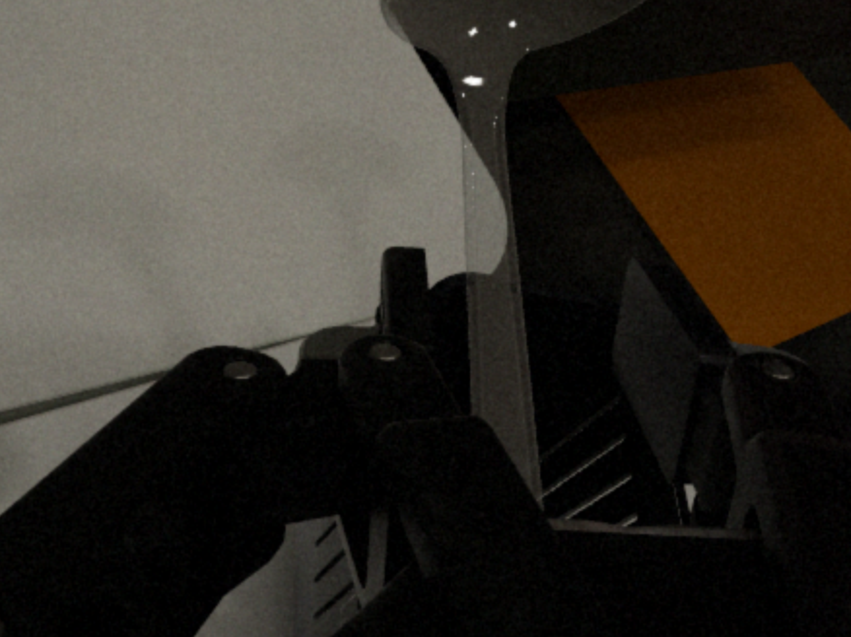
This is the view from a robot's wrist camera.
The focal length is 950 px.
**How far are the tips of the gripper jaws from pixel (265, 70)?**
about 268 mm

